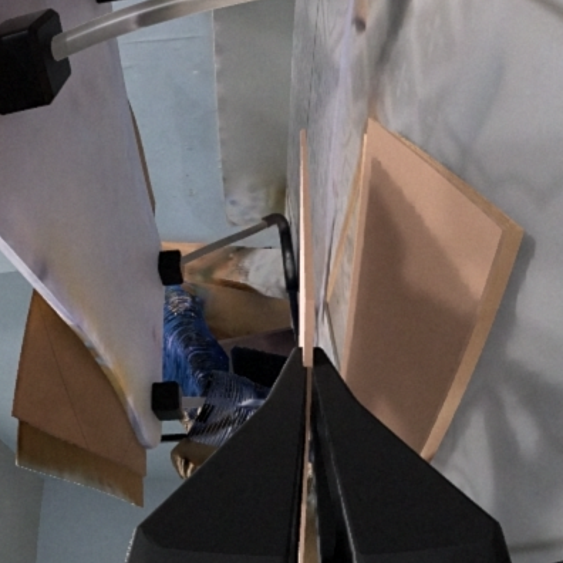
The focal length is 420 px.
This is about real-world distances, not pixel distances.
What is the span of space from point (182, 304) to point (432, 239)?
641 mm

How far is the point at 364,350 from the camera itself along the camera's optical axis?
26.8 centimetres

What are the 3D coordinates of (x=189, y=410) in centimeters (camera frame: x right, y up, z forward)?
(-17.6, -24.4, 76.5)

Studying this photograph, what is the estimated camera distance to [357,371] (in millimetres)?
290

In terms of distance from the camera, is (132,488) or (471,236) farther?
(132,488)

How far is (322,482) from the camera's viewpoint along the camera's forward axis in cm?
9.3

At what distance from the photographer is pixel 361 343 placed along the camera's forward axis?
274mm

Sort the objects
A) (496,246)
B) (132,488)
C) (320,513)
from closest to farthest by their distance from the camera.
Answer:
(320,513) < (496,246) < (132,488)

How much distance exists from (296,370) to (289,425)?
2.6 cm

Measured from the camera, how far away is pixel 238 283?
798 millimetres

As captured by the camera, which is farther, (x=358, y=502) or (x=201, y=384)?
(x=201, y=384)

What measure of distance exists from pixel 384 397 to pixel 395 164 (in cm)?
13.0

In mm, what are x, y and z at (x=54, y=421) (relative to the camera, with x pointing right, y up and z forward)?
(-184, -112, 294)

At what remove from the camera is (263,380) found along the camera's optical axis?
66.7cm

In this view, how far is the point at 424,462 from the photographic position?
0.057 metres

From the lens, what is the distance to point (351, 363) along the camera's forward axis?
12.01 inches

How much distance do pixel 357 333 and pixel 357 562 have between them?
0.248 metres
